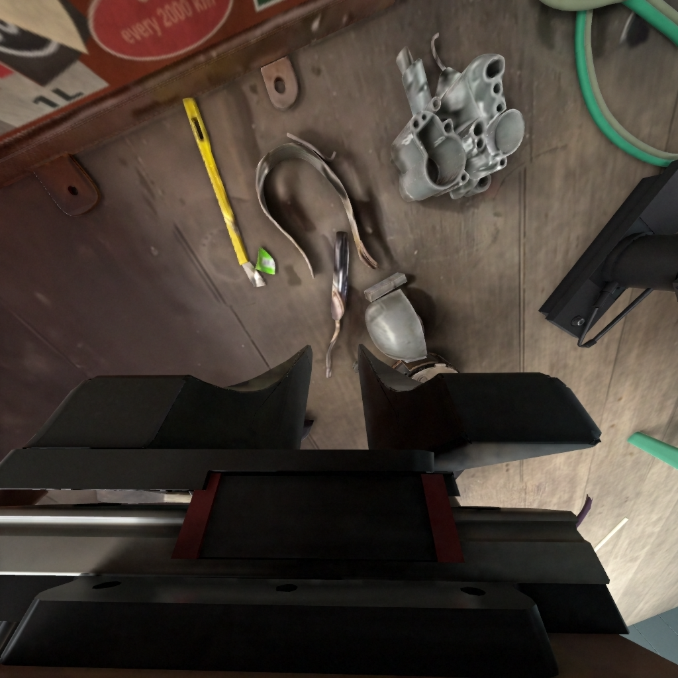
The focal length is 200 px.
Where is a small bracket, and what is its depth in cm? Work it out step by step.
Pixel: (277, 68)
Edges: (266, 89), (297, 79)
Size in the image = √((297 - 266)² + (89 - 79)²) = 33 px
Actual size ≈ 2.8 cm
Distance = focal length · actual size / size in the image = 200 · 2.8 / 33 = 17.0 cm
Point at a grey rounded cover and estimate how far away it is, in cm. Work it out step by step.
Pixel: (387, 332)
Edges: (379, 282), (408, 362)
Size in the image = √((408 - 379)² + (362 - 282)²) = 85 px
Actual size ≈ 10.8 cm
Distance = focal length · actual size / size in the image = 200 · 10.8 / 85 = 25.4 cm
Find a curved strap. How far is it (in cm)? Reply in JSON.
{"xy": [270, 161], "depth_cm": 18.7}
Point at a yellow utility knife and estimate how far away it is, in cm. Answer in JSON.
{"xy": [224, 207], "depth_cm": 20.3}
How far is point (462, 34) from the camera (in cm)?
18.5
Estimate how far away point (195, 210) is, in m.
0.205
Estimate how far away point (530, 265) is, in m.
0.282
